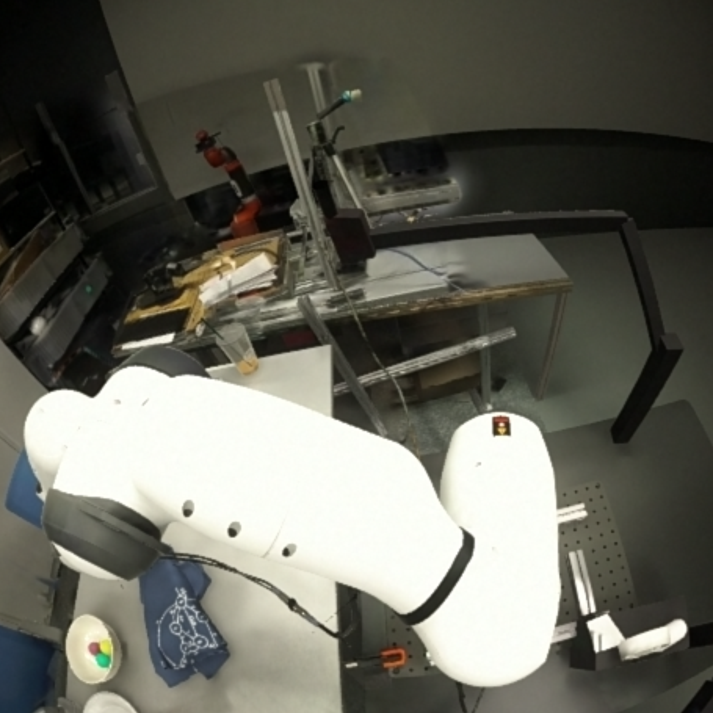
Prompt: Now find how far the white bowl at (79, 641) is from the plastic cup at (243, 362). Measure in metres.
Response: Around 0.942 m.

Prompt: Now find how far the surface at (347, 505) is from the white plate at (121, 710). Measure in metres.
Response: Around 0.951 m.

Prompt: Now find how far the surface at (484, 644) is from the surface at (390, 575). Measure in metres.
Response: Around 0.089 m.

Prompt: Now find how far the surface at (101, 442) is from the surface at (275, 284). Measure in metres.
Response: Around 1.128 m.

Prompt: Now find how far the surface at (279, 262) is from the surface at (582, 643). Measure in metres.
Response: Around 1.455 m.

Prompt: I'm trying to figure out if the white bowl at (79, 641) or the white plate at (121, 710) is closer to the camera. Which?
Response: The white plate is in front.

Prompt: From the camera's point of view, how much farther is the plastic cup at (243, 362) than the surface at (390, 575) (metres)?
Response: Close to 0.882 m.

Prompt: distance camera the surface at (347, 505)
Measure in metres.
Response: The camera is 0.203 m from the surface at (347, 505).

